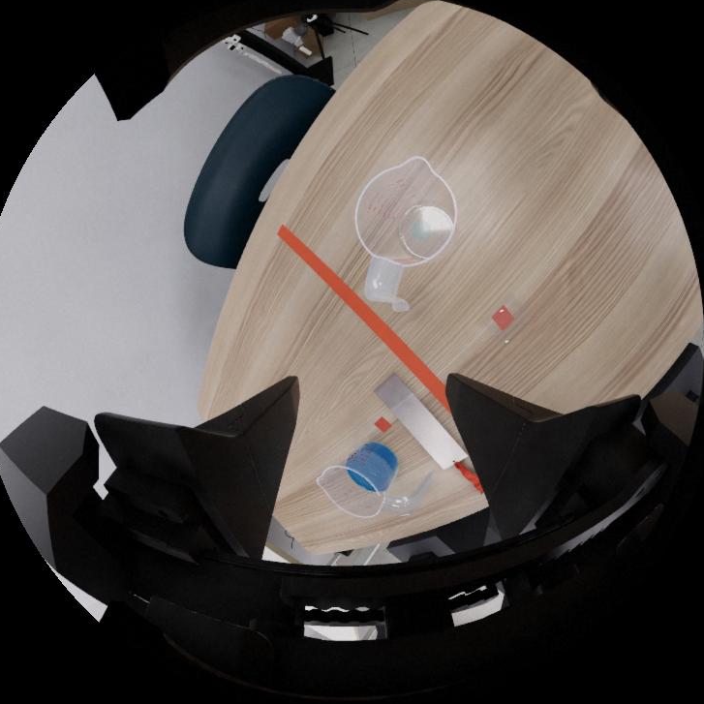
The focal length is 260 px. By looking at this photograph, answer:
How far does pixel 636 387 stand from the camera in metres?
0.164

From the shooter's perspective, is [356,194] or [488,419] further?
[356,194]

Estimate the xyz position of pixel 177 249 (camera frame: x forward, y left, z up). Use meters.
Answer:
(0.762, 0.656, 0.382)

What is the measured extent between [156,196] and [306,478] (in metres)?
1.050

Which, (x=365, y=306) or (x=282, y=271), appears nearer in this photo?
(x=365, y=306)

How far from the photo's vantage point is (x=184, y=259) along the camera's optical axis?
795mm

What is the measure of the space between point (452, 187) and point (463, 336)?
0.171 metres

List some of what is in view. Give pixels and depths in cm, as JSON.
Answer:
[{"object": "empty clear measuring cup", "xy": [407, 209], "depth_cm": 26.1}, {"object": "silver metal plate", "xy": [387, 390], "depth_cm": 33.9}]

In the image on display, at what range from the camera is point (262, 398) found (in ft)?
0.263

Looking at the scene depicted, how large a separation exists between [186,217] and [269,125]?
24.8 cm

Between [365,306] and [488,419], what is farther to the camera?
[365,306]

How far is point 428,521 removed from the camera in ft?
1.174

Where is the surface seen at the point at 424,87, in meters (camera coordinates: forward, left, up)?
(0.198, -0.095, 0.342)

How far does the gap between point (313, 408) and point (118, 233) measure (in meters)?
0.876

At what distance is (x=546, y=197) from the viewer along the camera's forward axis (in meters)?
0.181

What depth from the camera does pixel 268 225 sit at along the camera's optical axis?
382 millimetres

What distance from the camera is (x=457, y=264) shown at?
25.6 centimetres

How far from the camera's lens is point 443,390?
0.300 metres
